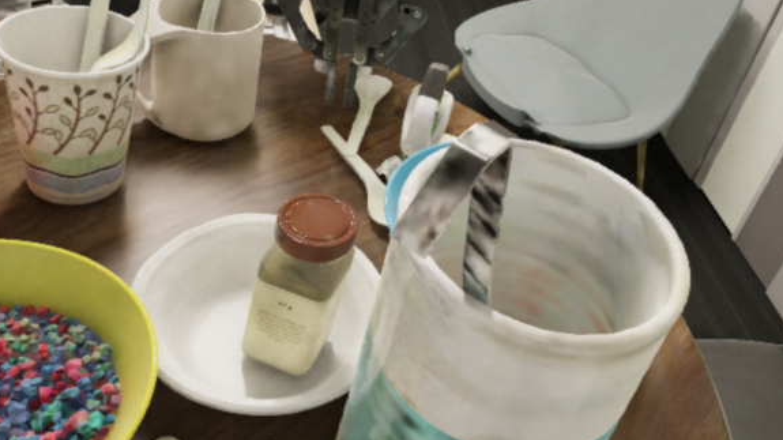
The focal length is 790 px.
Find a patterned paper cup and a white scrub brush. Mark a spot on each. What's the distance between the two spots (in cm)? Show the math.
Patterned paper cup: at (37, 57), depth ≈ 53.4 cm
White scrub brush: at (426, 130), depth ≈ 64.3 cm
Gap in the image plane ≈ 25.8 cm
Depth gap = 64.3 − 53.4 = 10.9 cm
Total distance = √(gap in the image plane² + depth gap²) = √(25.8² + 10.9²) = 28.0 cm
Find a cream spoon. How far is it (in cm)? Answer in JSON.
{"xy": [364, 86], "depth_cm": 74.7}
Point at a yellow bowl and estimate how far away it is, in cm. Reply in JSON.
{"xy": [26, 279], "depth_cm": 42.3}
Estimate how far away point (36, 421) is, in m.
0.385
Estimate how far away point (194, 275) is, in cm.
49.2
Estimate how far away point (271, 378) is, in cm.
46.9
